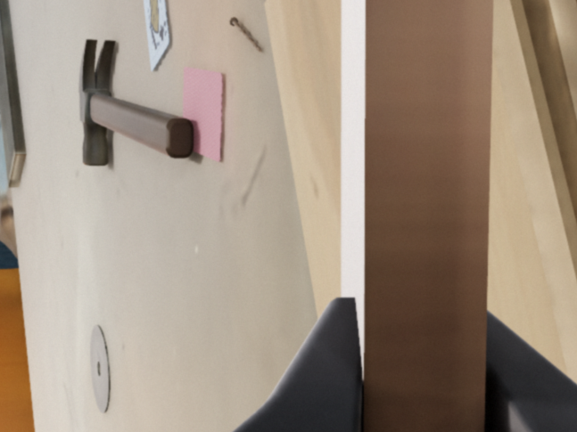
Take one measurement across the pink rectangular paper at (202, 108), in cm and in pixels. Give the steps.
Physical size ≈ 5.7 cm
Edges: (201, 154), (203, 69)
Size in the image = √((203 − 201)² + (154 − 69)²) = 85 px
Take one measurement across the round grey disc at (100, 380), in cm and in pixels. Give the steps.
Physical size ≈ 9.4 cm
Edges: (97, 325), (103, 413)
Size in the image = √((103 − 97)² + (413 − 325)²) = 88 px
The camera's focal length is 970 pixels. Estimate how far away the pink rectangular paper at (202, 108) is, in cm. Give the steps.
Distance from the camera = focal length × physical size ÷ size in the image = 970 × 5.7 ÷ 85 = 65.0 cm
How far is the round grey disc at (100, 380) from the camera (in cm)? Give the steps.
Distance from the camera = focal length × physical size ÷ size in the image = 970 × 9.4 ÷ 88 = 103.6 cm
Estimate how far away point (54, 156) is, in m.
1.234
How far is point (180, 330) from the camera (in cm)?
75.2
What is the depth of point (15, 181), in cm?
154.4
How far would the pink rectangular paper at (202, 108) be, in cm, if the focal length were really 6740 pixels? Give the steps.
Distance from the camera = focal length × physical size ÷ size in the image = 6740 × 5.7 ÷ 85 = 452.0 cm
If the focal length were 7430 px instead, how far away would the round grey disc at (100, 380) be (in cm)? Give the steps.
Distance from the camera = focal length × physical size ÷ size in the image = 7430 × 9.4 ÷ 88 = 793.7 cm
